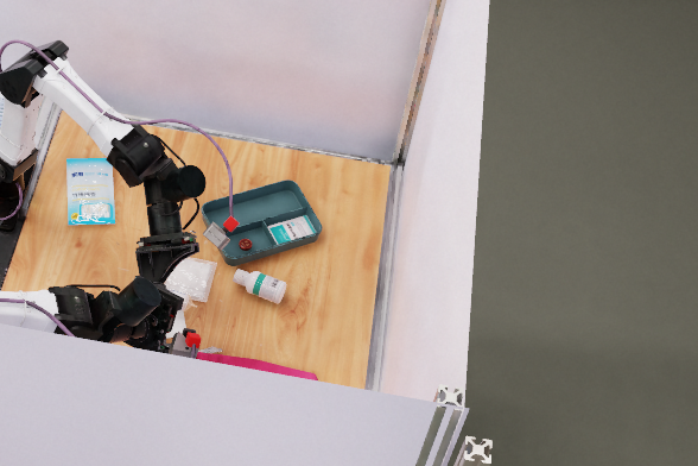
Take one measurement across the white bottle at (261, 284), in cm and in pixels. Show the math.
Real size: about 8.3 cm
Edges: (243, 278), (283, 293)
Size in pixels = sqrt((283 - 243)^2 + (293 - 278)^2) = 43 px
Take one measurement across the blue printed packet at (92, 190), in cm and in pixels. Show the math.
Real size: about 9.1 cm
Edges: (67, 191), (113, 190)
Size in pixels = sqrt((113 - 67)^2 + (191 - 190)^2) = 46 px
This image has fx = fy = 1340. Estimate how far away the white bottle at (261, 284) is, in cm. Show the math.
Depth = focal length * real size / size in pixels = 1340 * 8.3 / 43 = 258.7 cm
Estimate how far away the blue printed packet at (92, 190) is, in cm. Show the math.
Depth = focal length * real size / size in pixels = 1340 * 9.1 / 46 = 265.1 cm
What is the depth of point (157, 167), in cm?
232.9
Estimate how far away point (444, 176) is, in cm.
203.3
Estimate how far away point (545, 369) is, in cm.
354.6
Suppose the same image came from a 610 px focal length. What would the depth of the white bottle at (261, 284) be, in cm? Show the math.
Depth = focal length * real size / size in pixels = 610 * 8.3 / 43 = 117.7 cm
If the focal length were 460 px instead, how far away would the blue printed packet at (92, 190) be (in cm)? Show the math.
Depth = focal length * real size / size in pixels = 460 * 9.1 / 46 = 91.0 cm
